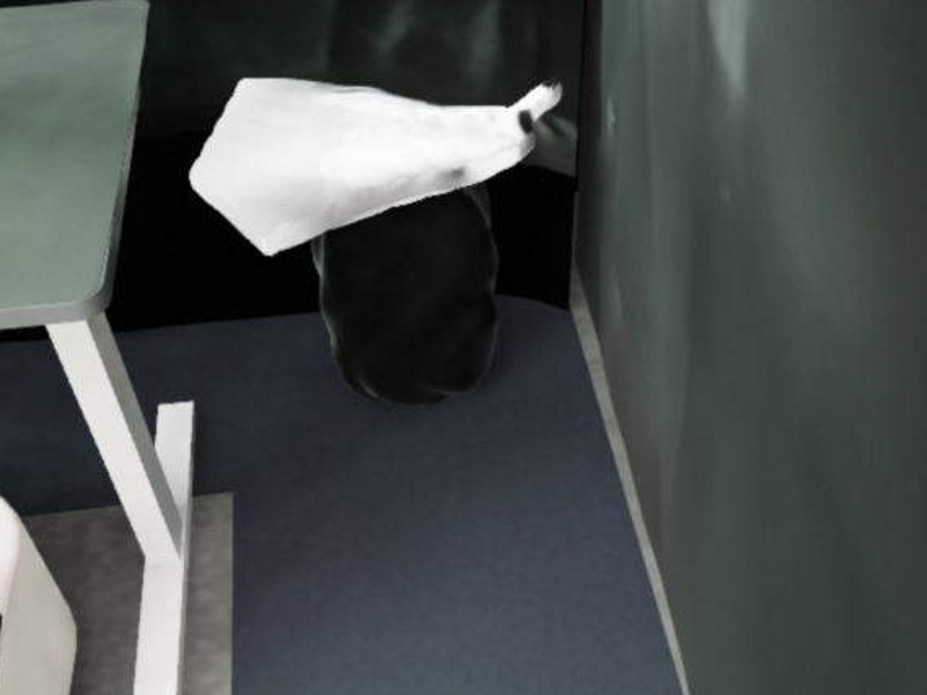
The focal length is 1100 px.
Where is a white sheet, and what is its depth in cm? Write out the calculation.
Location: (285, 183)
Edge pixels: (192, 166), (509, 166)
Size in the image = 509 - 192 = 317 px
True size ≈ 44.7 cm
Distance from the camera = focal length × true size / size in the image = 1100 × 44.7 / 317 = 155.1 cm
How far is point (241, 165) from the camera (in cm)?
149.7
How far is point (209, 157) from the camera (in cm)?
151.8
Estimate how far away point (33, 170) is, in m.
1.17
